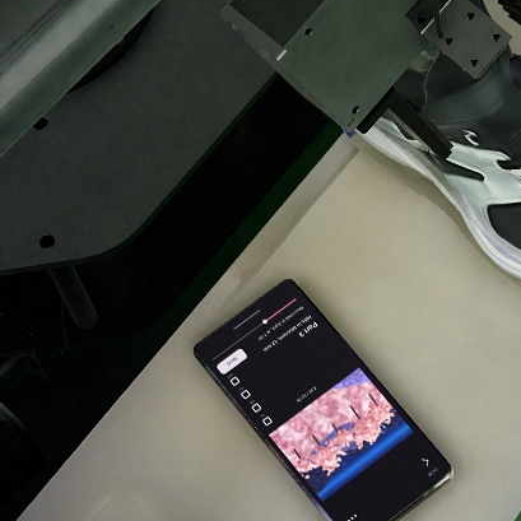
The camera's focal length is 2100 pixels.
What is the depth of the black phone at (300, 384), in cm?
129.0
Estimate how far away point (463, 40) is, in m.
0.998
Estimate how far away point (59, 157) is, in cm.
171.3
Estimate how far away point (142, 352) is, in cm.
198.5
